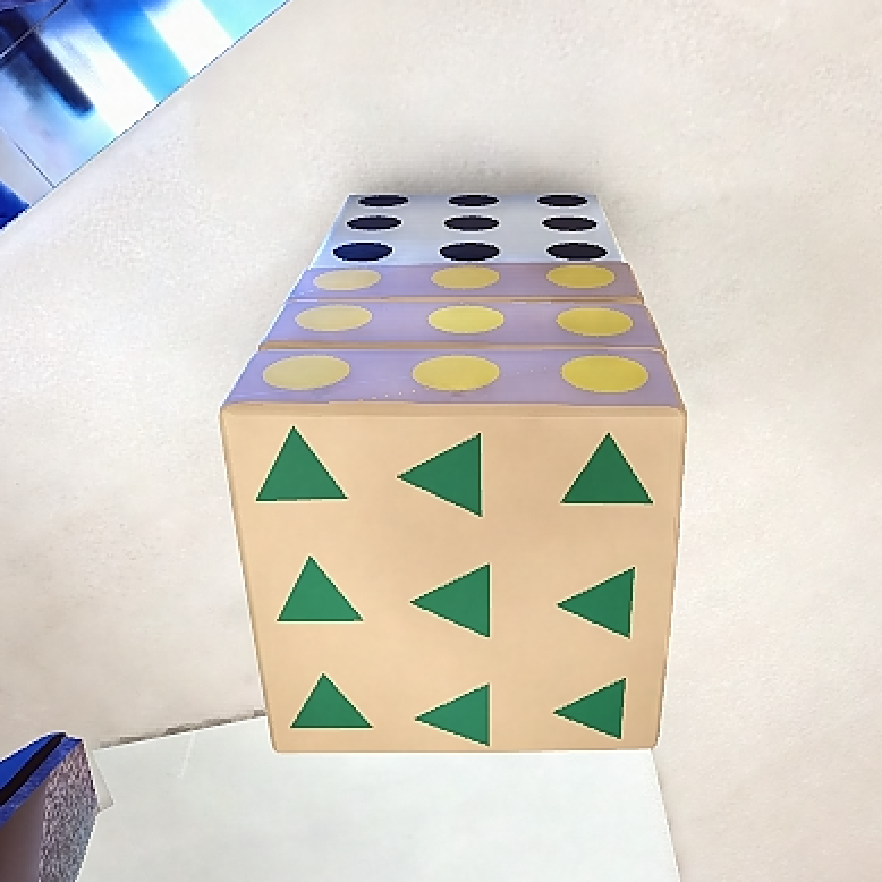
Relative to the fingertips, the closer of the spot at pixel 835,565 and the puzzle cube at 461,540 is the puzzle cube at 461,540.
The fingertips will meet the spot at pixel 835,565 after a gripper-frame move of 0.093 m right, 0.082 m down and 0.152 m forward.
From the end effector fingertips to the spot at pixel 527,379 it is 0.048 m.
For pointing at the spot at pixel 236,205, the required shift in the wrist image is up.
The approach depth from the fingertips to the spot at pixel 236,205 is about 0.149 m.
